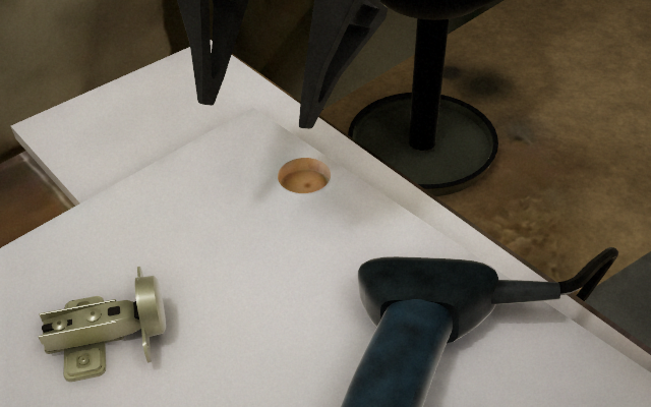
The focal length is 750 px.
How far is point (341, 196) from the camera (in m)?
0.48
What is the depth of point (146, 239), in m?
0.46
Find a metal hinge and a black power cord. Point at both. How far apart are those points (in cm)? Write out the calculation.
Metal hinge: at (64, 329), depth ≈ 39.5 cm
Black power cord: at (586, 276), depth ≈ 40.7 cm
Offset across the image ≈ 28.1 cm
Depth offset = 40.7 - 39.5 = 1.2 cm
Distance = √(offset across the image² + depth offset²) = √(28.1² + 1.2²) = 28.1 cm
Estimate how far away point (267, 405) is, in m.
0.38
